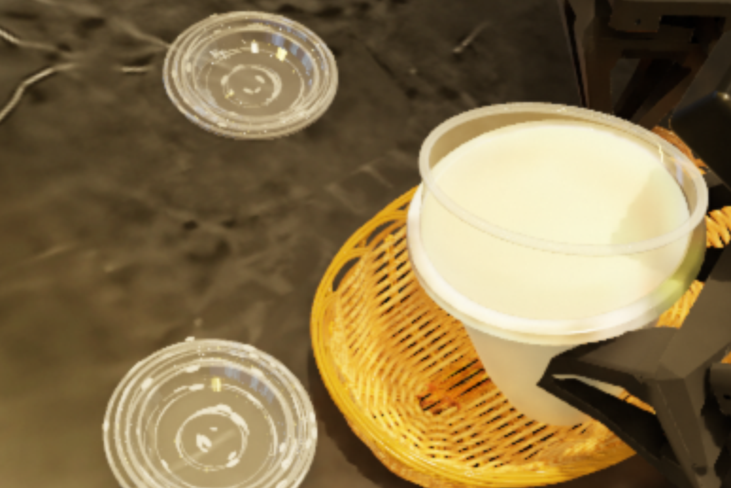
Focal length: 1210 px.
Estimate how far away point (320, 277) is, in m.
0.584
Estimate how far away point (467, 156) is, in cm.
44.2
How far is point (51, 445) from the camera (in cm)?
52.7
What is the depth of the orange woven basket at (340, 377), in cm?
52.7
